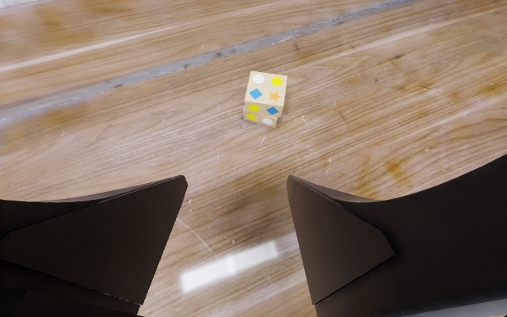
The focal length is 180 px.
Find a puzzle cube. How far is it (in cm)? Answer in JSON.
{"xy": [262, 94], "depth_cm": 22.8}
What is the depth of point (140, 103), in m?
0.280
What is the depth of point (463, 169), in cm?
25.0
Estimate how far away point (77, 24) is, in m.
0.338
